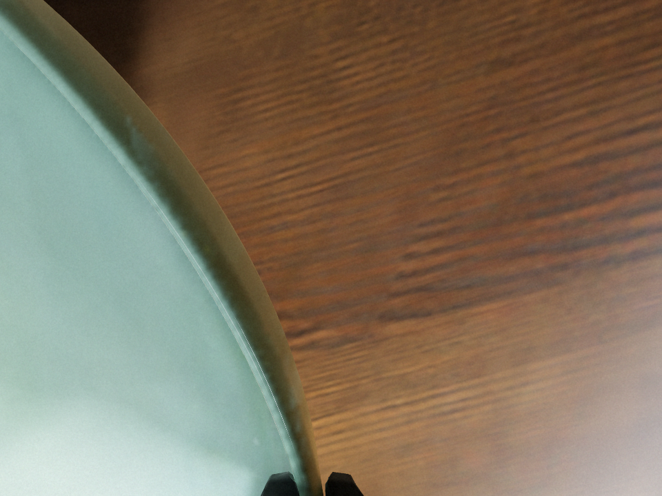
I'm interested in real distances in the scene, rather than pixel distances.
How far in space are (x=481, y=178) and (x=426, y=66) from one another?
35mm

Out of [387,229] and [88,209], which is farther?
[387,229]

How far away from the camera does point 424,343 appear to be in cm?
20.3

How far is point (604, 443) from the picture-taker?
0.207m

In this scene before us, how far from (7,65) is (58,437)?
64mm

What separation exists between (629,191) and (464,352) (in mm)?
66

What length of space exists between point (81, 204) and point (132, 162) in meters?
0.034

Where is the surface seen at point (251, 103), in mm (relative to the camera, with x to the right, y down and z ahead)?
(-22, -41, 192)

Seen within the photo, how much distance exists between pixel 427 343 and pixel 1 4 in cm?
16.1

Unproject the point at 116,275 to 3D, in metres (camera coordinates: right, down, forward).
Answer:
(-0.031, 0.004, 0.098)

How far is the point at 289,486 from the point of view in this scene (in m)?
0.087

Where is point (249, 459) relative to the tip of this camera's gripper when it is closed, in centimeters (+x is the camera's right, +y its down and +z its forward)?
(-1.0, -0.4, 1.0)

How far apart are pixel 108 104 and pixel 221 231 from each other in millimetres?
18

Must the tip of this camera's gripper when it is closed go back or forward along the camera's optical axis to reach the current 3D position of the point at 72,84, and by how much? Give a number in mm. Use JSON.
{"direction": "back", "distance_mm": 33}

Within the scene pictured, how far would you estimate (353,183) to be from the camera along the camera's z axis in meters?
0.195

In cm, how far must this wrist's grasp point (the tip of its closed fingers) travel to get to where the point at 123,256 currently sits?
4.4

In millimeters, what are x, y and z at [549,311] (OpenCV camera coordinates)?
(64, 18, 199)

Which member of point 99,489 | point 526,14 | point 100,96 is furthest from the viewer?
point 526,14

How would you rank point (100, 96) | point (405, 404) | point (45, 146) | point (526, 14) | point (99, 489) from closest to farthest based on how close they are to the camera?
point (100, 96)
point (45, 146)
point (99, 489)
point (526, 14)
point (405, 404)

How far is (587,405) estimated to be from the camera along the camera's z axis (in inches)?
8.05

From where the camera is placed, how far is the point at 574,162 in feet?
0.625

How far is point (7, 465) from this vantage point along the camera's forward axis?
127mm

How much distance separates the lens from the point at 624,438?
206 mm

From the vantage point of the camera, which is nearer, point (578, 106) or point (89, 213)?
point (89, 213)

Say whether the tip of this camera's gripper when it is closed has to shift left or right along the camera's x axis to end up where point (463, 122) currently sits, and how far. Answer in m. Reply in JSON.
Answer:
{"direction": "right", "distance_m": 0.039}

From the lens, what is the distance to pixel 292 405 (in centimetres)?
7.5

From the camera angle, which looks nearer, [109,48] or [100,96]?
[100,96]
